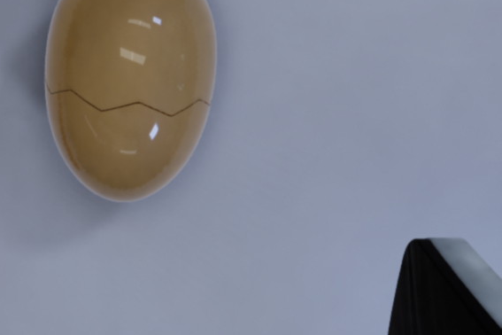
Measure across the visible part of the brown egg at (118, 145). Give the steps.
Actual span ~ 3.6 cm
Edge pixels: (54, 137), (192, 155)
Span in pixels = sqrt((192 - 54)**2 + (155 - 137)**2) = 139 px
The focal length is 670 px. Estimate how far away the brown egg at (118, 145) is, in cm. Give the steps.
Depth = focal length * actual span / span in pixels = 670 * 3.6 / 139 = 17.4 cm
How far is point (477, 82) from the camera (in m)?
0.202
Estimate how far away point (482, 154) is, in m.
0.213
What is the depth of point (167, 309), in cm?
24.1
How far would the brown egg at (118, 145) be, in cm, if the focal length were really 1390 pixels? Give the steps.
Depth = focal length * actual span / span in pixels = 1390 * 3.6 / 139 = 36.0 cm
